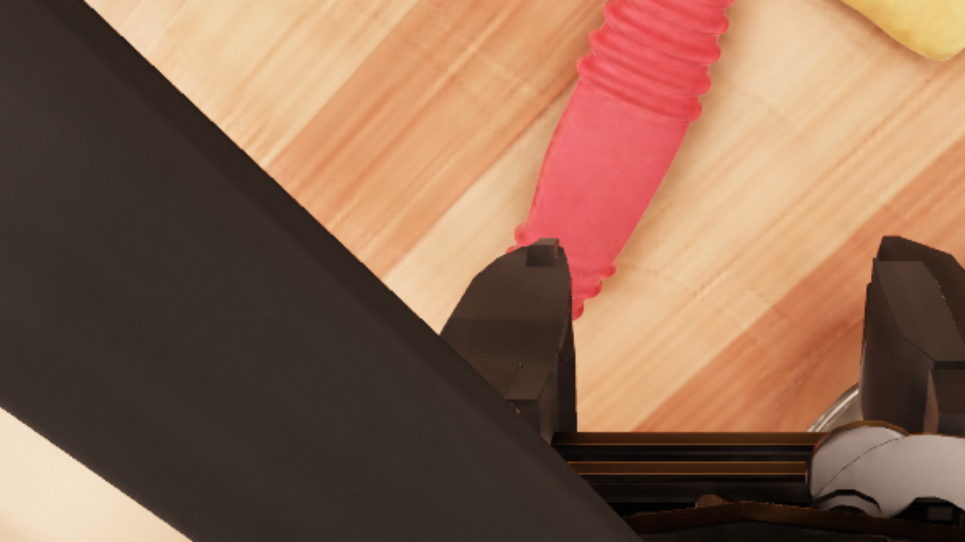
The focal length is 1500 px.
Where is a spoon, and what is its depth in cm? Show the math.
Pixel: (615, 174)
Edges: (575, 87), (683, 137)
Size in the image = sqrt((683 - 575)^2 + (137 - 87)^2) = 119 px
True size ≈ 2.1 cm
Distance from the camera = focal length * true size / size in the image = 1500 * 2.1 / 119 = 26.5 cm
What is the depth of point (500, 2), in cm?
26.1
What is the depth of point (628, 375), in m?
0.30
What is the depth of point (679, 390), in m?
0.30
